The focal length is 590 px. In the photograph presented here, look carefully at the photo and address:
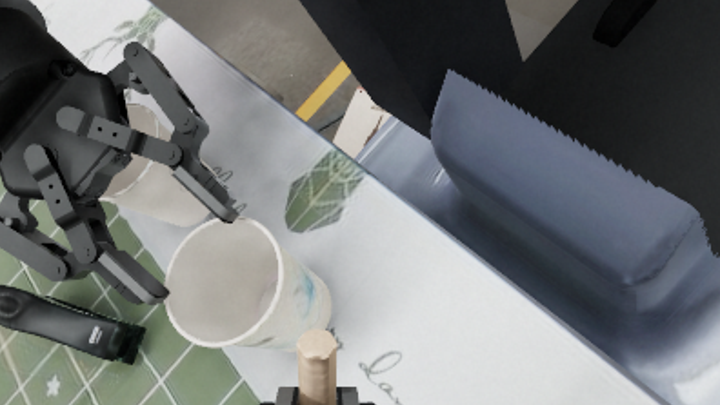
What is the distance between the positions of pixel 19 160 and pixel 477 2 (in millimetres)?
458

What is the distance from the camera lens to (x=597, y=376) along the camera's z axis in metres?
0.297

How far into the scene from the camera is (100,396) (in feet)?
1.356

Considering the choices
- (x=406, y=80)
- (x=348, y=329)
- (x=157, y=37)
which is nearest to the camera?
(x=348, y=329)

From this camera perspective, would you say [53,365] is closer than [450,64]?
Yes

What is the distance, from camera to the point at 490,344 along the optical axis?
32.2 centimetres

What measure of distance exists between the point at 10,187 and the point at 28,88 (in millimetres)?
56

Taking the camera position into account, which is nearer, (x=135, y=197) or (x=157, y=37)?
(x=135, y=197)

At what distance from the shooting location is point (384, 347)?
344 mm

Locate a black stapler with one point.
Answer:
[50, 325]

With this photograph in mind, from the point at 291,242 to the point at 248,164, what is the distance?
0.081 meters

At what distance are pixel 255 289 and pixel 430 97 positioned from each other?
341mm

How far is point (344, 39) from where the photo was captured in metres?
0.630

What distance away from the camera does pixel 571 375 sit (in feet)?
0.989

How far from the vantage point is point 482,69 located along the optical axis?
0.679 metres

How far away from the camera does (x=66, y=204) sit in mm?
301

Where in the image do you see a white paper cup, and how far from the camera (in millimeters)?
(222, 269), 356 millimeters

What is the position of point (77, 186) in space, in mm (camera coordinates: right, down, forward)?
(-152, -9, 308)

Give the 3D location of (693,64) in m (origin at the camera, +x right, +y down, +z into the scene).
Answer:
(0.496, -0.206, 0.910)
